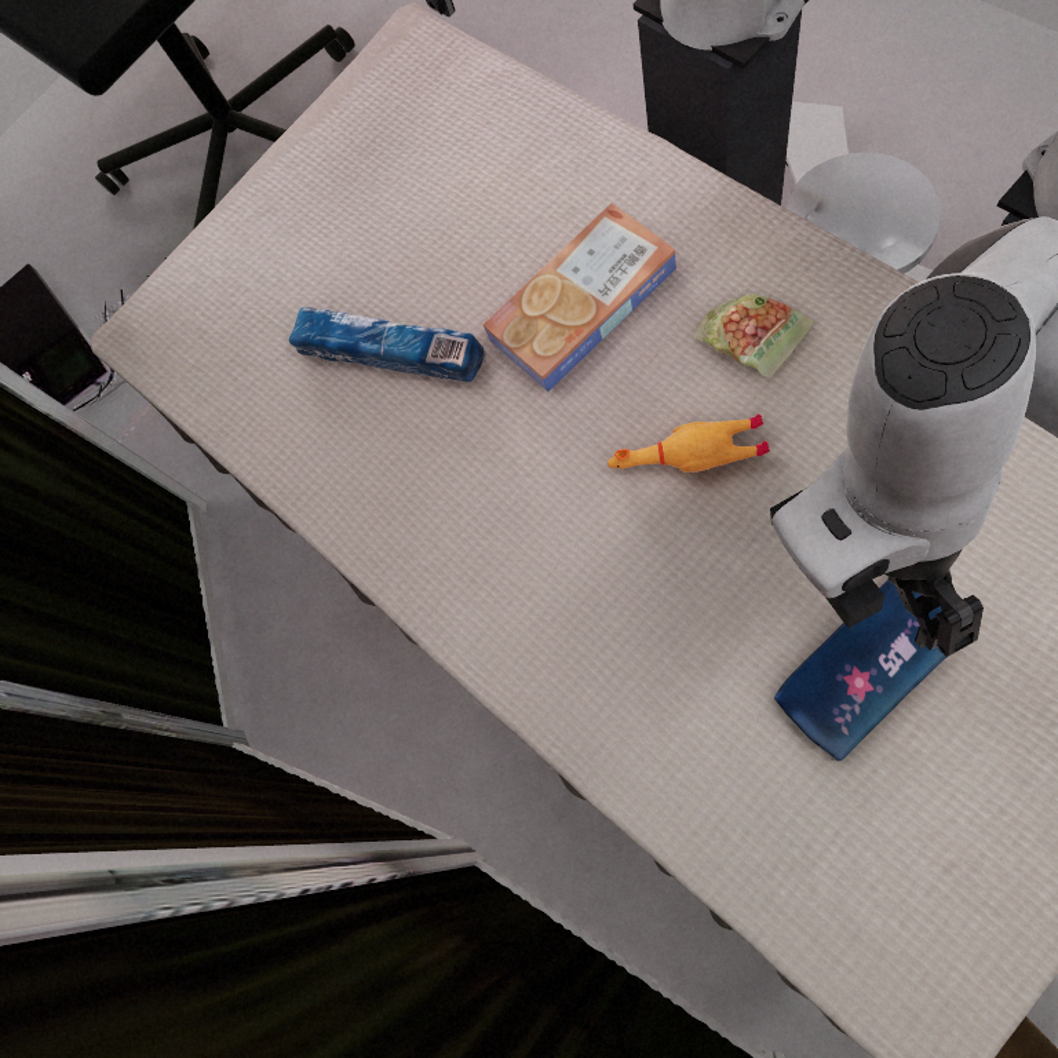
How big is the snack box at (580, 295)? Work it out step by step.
True size: about 20.3 cm
Endpoints: (513, 360), (648, 230)
Size in the image = sqrt((648 - 513)^2 + (360 - 230)^2) = 187 px
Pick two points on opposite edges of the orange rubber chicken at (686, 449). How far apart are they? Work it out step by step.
True size: about 5.1 cm
Endpoints: (682, 424), (691, 472)
Size in the image = sqrt((691 - 682)^2 + (472 - 424)^2) = 49 px
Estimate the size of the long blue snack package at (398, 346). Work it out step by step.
True size: about 21.9 cm
Endpoints: (293, 329), (483, 360)
Size in the image = sqrt((483 - 293)^2 + (360 - 329)^2) = 193 px
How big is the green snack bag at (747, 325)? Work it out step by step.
True size: about 9.5 cm
Endpoints: (715, 307), (793, 351)
Size in the image = sqrt((793 - 715)^2 + (351 - 307)^2) = 90 px
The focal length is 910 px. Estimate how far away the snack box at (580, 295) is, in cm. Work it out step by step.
Depth = focal length * true size / size in the image = 910 * 20.3 / 187 = 98.8 cm
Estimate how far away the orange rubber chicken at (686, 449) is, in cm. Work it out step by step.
Depth = focal length * true size / size in the image = 910 * 5.1 / 49 = 94.7 cm
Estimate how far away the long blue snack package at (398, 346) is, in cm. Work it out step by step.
Depth = focal length * true size / size in the image = 910 * 21.9 / 193 = 103.3 cm
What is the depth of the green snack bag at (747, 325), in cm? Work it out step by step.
Depth = focal length * true size / size in the image = 910 * 9.5 / 90 = 96.1 cm
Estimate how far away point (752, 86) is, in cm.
113.5
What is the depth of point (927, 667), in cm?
80.5
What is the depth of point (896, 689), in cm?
80.4
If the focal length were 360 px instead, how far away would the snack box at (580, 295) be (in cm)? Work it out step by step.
Depth = focal length * true size / size in the image = 360 * 20.3 / 187 = 39.1 cm
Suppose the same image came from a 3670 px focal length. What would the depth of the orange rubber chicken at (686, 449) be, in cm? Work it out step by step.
Depth = focal length * true size / size in the image = 3670 * 5.1 / 49 = 382.0 cm
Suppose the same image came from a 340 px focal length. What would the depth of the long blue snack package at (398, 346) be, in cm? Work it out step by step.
Depth = focal length * true size / size in the image = 340 * 21.9 / 193 = 38.6 cm
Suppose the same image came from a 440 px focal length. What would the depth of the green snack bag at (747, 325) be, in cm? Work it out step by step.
Depth = focal length * true size / size in the image = 440 * 9.5 / 90 = 46.4 cm
